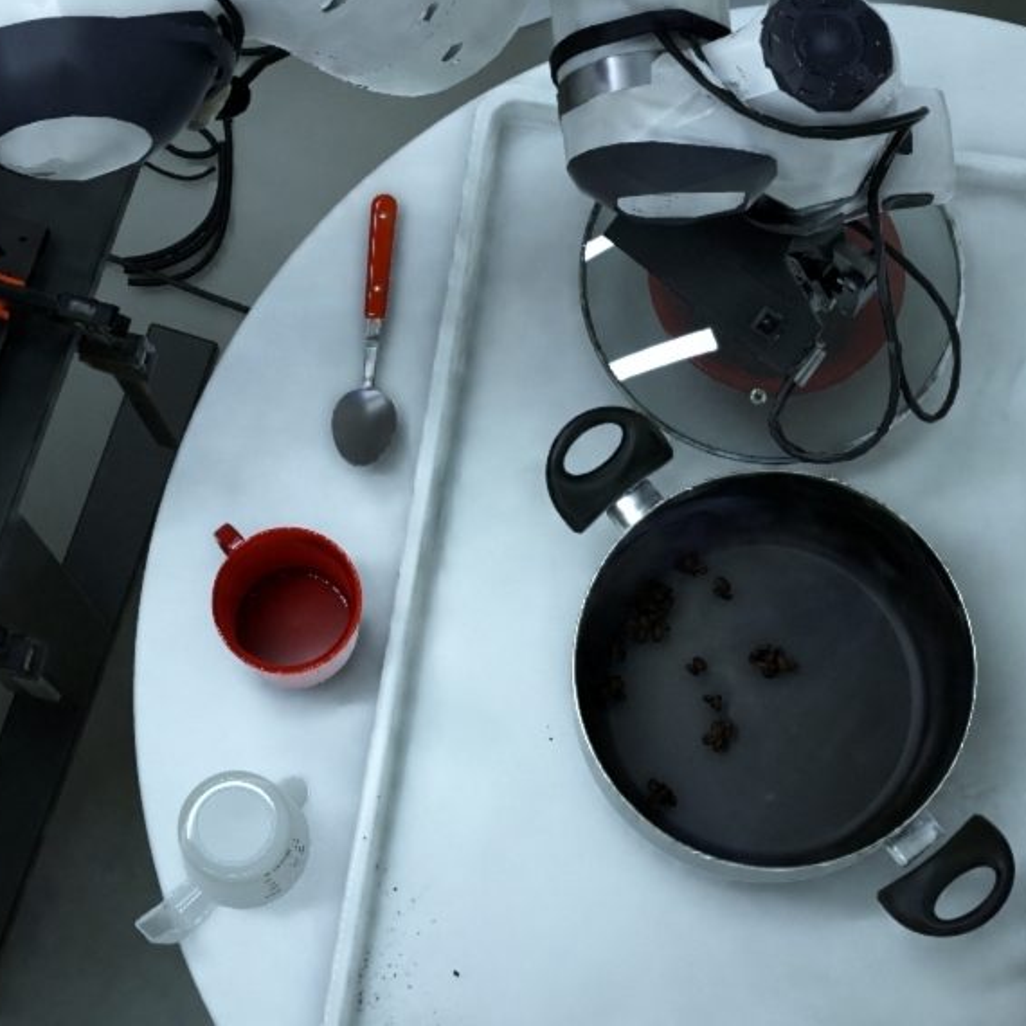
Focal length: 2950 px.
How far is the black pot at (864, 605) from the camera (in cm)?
182.9
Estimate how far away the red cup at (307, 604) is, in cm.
178.2
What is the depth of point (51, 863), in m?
2.586
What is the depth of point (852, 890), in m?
1.834
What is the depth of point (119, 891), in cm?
258.1
